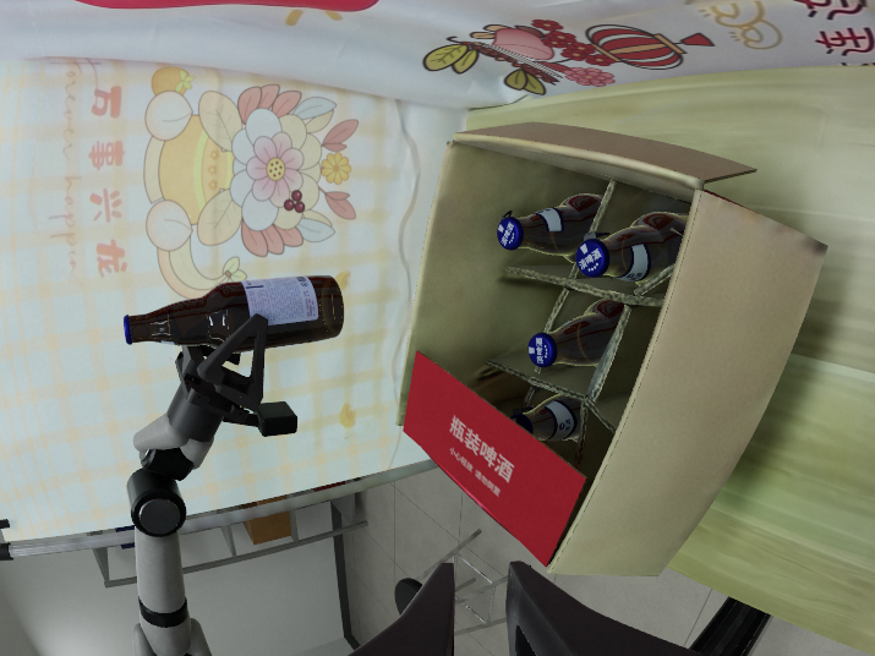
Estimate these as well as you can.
Up or down, going by the wrist camera, to point the end effector at the spot at pixel (810, 291)?

Up.

Robot self-check: advance 30 centimetres in gripper direction; still short of the spot at pixel (786, 345)? Write 1 for yes and 0 for no.

0

What move do the gripper fingers need, in their own frame, to reach the spot at pixel (267, 290)? Roughly is fine. Don't use digits.

Eighteen centimetres to the left / four centimetres up / thirty-five centimetres forward.

Teleop check — nudging the hand 25 centimetres forward, would it still be short of the spot at pixel (810, 291)? Write 1 for yes and 0 for no.

0

I need to point straight at the spot at pixel (786, 345). How much left/right, how much up/down? Roughly is fine. Don't use digits.

Twenty centimetres to the right / two centimetres up.

